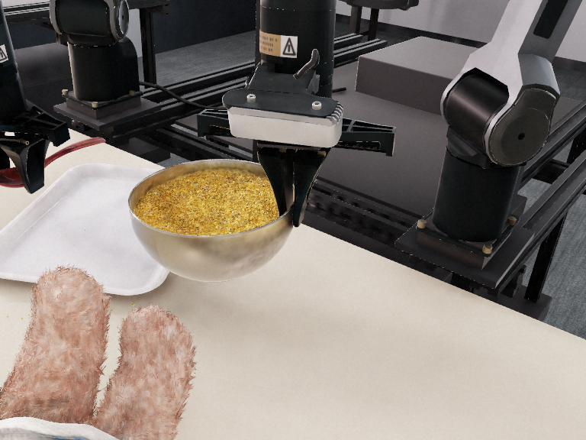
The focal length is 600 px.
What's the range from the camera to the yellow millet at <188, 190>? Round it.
57 cm

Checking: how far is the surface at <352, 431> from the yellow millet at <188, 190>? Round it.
26 cm

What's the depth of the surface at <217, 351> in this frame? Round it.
52 cm

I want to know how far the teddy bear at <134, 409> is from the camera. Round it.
36 cm

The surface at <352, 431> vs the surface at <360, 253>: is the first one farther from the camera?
No

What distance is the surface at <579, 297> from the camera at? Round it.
189 cm

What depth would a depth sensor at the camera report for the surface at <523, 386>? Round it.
50 cm

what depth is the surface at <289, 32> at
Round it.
43 cm

